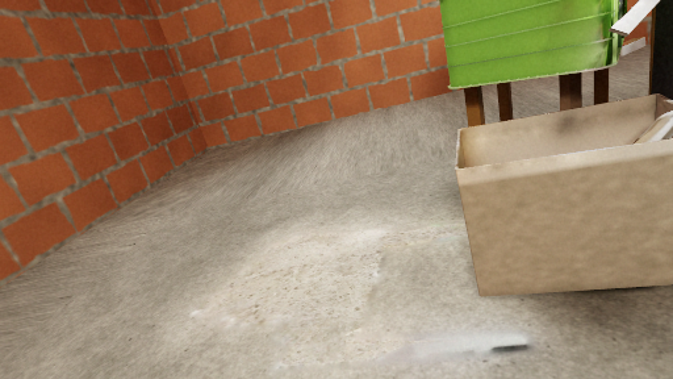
Operator: How far away does pixel <630, 111> sit from the point where this was shot, in centimetres?
Robot: 73.4 cm
Operator: Measure the cardboard box at <533, 232> to pixel <603, 182>, straight line. Measure in centimetres.
Robot: 13.3 cm
Operator: Give me the range from the camera to pixel <646, 205>. Measure in centimetres.
Robot: 59.4 cm
Operator: What's the z-distance of the cardboard box at <533, 232> from the camera, in centimetres?
Robot: 65.4 cm
